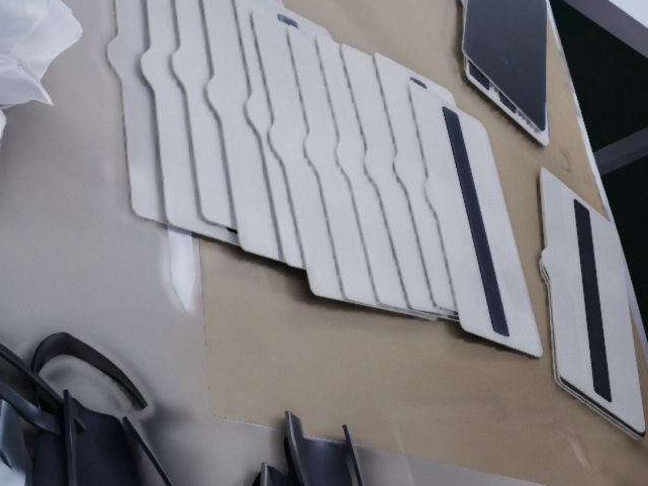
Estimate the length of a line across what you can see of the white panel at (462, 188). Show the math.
Physical span: about 28.0 cm
Opposite edges: (439, 97), (502, 344)
Span in the image = sqrt((502 - 439)^2 + (344 - 97)^2) = 255 px
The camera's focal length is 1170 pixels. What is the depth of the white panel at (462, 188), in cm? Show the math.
Depth = focal length * physical span / span in the image = 1170 * 28.0 / 255 = 128.5 cm
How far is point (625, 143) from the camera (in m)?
2.45
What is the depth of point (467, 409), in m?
1.08
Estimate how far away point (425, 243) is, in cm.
113.2
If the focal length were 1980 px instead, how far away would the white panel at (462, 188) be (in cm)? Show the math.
Depth = focal length * physical span / span in the image = 1980 * 28.0 / 255 = 217.4 cm
